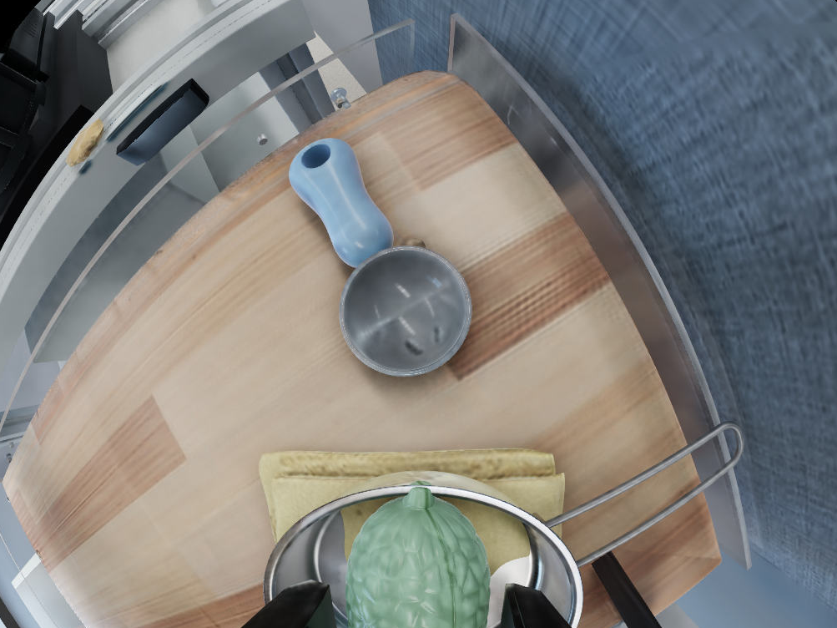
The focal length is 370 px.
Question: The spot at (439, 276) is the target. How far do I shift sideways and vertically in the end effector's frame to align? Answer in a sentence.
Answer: The gripper should go 0.3 inches right and 3.9 inches up.

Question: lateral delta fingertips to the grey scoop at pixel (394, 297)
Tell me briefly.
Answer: Should be 0.3 inches left.

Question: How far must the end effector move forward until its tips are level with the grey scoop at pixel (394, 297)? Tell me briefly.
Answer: About 1.0 inches along the axis.

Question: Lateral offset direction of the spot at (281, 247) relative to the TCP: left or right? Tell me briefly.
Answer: My answer: left.

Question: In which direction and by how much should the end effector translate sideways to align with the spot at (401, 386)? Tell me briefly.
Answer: About 0.2 inches left, I think.

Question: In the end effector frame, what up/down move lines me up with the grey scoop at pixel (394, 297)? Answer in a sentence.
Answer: Shift 3.7 inches up to line up.

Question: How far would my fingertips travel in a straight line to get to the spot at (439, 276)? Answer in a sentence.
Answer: I estimate 4.0 inches.

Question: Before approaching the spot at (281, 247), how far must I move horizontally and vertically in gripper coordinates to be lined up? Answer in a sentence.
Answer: Move 1.9 inches left and 4.5 inches up.

